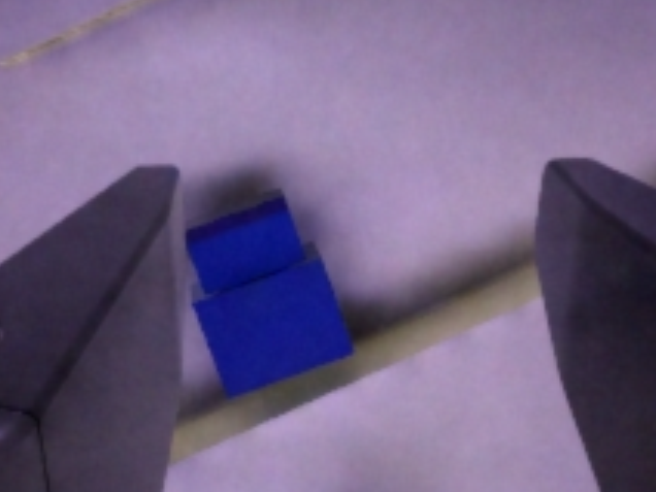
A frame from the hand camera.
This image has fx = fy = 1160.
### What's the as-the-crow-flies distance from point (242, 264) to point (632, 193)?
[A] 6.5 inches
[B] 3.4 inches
B

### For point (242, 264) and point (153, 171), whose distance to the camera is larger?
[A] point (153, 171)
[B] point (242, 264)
B

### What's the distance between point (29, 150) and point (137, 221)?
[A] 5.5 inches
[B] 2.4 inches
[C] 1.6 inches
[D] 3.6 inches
D

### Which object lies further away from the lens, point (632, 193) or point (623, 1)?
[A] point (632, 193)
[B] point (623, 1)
B

